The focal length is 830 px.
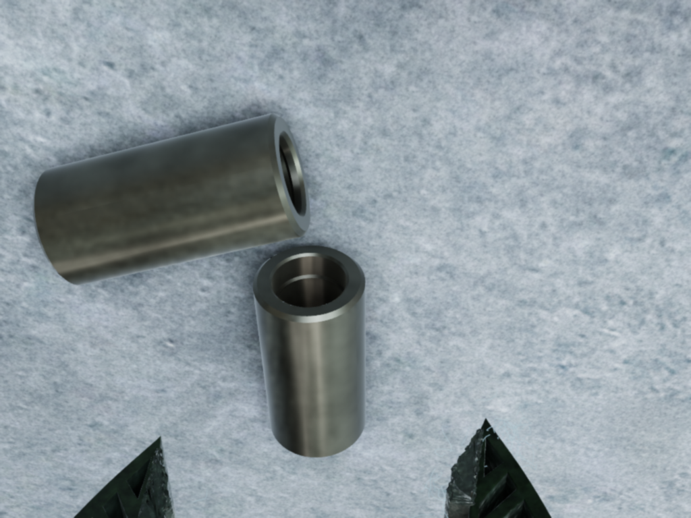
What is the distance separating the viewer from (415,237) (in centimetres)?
13.8

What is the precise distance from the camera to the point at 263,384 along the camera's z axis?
0.16 m

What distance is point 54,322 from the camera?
5.94 inches

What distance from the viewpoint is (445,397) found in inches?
6.54

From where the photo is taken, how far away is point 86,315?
15.0cm

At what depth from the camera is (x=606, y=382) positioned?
0.537 ft

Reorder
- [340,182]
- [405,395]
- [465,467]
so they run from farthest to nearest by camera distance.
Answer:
1. [405,395]
2. [340,182]
3. [465,467]

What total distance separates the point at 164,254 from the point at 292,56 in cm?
3.3

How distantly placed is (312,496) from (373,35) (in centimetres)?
11.4

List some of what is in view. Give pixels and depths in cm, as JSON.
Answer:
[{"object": "metal sleeve", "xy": [308, 328], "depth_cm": 12.6}]

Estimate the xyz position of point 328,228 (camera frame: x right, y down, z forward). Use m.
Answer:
(-0.003, -0.005, 0.137)

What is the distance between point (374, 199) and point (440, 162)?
0.041 feet

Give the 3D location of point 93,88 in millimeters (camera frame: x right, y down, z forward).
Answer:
(-36, -25, 119)

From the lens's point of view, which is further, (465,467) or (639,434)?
(639,434)

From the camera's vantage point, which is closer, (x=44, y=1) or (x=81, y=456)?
(x=44, y=1)

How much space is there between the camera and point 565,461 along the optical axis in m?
0.18

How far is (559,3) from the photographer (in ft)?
0.36
